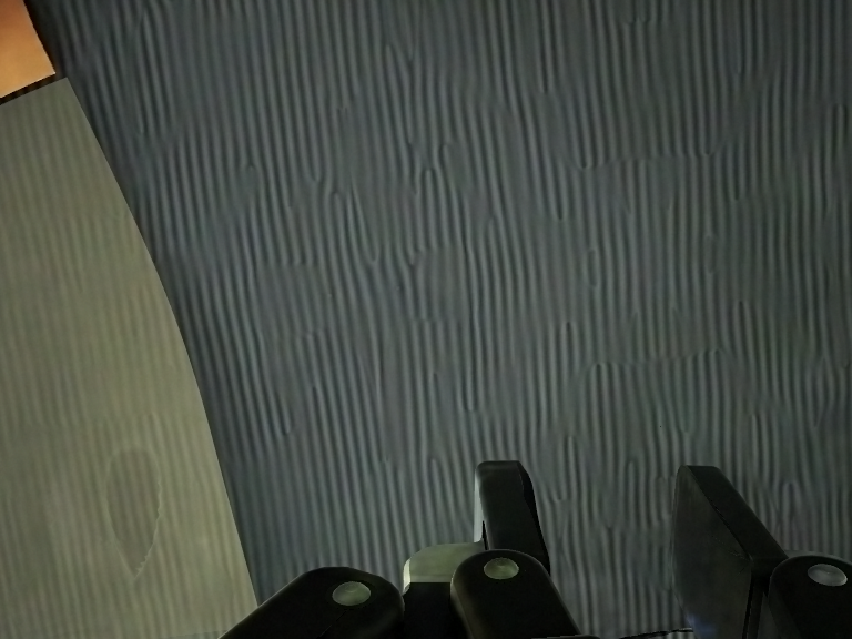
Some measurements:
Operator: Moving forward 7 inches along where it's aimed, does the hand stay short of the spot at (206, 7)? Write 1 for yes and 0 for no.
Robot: 0
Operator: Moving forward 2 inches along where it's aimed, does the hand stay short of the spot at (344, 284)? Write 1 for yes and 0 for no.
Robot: 1
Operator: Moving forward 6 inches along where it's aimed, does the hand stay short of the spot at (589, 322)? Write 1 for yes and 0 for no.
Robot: 0
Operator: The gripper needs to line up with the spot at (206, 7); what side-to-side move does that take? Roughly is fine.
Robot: left: 3 inches
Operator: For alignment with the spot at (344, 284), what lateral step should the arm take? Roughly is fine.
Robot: left: 2 inches
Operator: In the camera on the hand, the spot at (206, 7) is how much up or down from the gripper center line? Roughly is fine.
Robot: up: 3 inches
